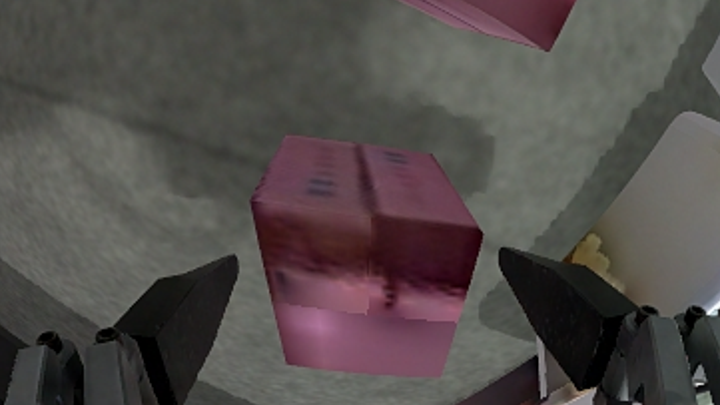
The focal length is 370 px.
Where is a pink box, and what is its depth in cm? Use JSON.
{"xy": [385, 218], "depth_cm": 9.4}
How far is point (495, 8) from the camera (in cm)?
6.8
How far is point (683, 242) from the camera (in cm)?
9.9
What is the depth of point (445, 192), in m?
0.116
